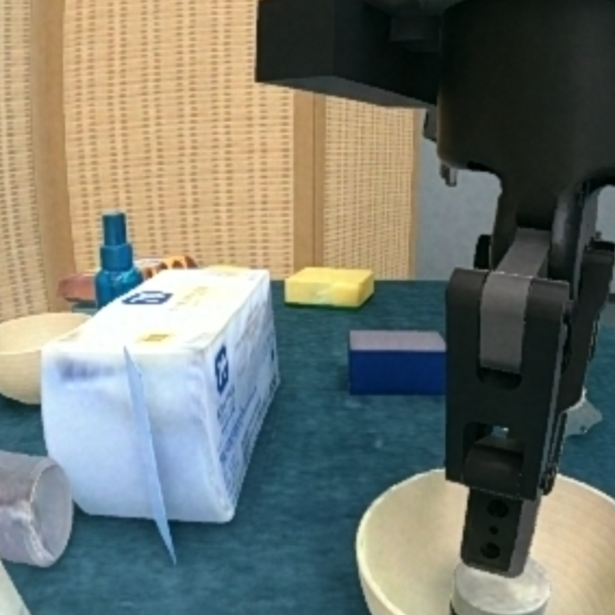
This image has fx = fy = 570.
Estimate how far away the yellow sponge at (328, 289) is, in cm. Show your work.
Real span ≈ 12.1 cm
Edge pixels: (284, 289), (373, 289)
Span in the image = 373 − 284 = 89 px
Distance from the camera = focal length × real span / span in the image = 570 × 12.1 / 89 = 77.5 cm
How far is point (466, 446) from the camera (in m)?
0.139
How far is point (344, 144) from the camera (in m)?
1.041
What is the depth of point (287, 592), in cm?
25.9
